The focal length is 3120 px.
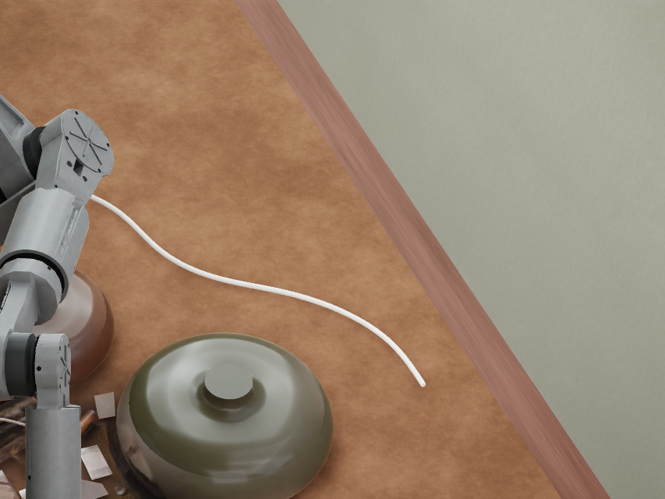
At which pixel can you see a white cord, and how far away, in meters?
(267, 288), 2.696 meters

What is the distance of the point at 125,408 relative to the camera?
8.371ft

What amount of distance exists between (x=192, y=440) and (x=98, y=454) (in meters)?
0.090

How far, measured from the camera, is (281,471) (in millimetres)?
2515

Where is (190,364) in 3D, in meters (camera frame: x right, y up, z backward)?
(-0.117, -0.095, -2.569)

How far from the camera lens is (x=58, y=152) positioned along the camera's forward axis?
7.995ft

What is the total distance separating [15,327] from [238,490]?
0.323m

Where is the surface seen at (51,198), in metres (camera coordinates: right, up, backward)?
(-0.214, 0.039, -2.374)

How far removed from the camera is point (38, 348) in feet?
7.301

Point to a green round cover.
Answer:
[228,440]

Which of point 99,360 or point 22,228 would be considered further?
point 99,360

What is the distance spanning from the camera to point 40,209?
236.2cm

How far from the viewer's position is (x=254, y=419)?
2.532 meters

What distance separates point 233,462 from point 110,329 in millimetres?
194

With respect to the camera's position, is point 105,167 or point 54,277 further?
point 105,167

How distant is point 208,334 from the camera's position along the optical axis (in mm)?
2607

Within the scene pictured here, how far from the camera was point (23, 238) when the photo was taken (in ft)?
7.650

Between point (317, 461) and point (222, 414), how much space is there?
0.286 ft

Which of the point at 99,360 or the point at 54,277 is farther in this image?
the point at 99,360
